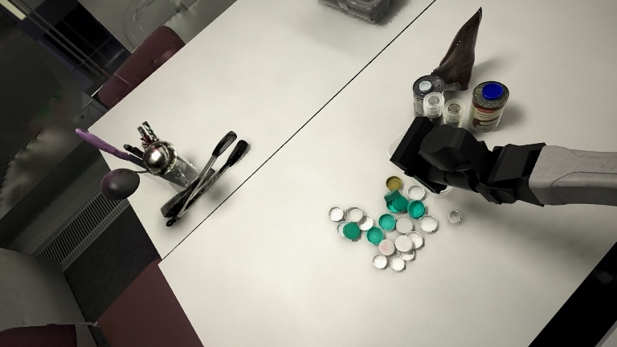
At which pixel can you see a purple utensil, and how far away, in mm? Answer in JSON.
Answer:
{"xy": [90, 137], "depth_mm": 843}

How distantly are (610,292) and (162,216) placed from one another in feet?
4.971

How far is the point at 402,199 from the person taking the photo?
0.792m

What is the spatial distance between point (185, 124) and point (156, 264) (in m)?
0.567

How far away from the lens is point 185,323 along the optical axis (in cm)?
113.2

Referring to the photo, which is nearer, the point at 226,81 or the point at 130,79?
the point at 226,81

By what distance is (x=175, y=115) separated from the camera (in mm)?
1204

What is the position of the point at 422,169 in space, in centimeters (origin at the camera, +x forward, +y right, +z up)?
(59.3, 21.0, 0.8)

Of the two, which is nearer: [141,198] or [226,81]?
[141,198]

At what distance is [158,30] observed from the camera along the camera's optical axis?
1447 millimetres

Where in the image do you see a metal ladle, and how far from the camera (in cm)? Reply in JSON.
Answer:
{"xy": [161, 160], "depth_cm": 75.6}

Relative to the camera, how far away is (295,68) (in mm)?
1126

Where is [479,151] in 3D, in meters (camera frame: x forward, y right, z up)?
(0.473, 0.250, 0.032)

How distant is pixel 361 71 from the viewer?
40.87 inches

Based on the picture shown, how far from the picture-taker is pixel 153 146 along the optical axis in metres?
0.765

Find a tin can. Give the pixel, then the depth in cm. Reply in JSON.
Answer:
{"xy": [482, 119], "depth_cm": 77.9}

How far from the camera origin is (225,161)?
40.72 inches

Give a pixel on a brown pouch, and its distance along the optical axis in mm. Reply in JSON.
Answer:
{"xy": [456, 70], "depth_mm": 844}

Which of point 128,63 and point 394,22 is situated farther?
point 128,63

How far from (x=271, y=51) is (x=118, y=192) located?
731 millimetres

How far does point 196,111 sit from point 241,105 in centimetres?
18.4

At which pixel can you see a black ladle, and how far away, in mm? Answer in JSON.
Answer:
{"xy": [123, 181], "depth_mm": 772}
